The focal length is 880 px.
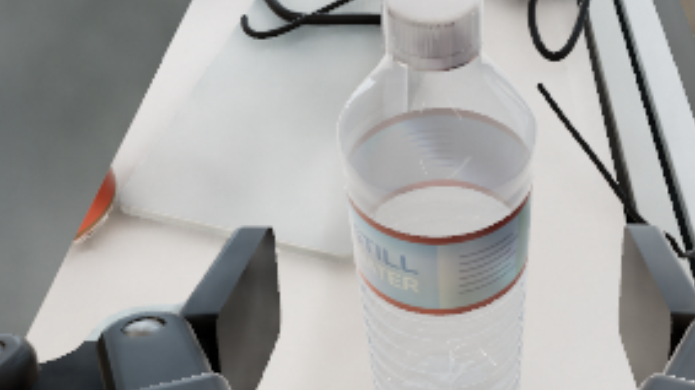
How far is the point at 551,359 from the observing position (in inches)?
14.96

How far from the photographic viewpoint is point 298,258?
43.9 cm

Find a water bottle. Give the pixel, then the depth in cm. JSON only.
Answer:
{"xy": [460, 199], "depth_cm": 24.7}

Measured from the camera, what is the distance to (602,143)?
477 mm

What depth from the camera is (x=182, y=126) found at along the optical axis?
0.511 metres

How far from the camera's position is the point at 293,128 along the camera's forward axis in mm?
500

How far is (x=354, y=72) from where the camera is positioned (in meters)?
0.533

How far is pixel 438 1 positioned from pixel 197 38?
0.378 meters

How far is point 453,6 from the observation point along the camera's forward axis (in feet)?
0.756

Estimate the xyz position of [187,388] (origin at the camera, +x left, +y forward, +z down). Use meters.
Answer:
(0.016, 0.096, 0.020)

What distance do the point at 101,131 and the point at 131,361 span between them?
234mm

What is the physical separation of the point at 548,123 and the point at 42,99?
0.960ft

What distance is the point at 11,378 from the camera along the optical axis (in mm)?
112

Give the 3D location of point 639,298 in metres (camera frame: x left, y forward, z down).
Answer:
(-0.048, 0.138, 0.017)
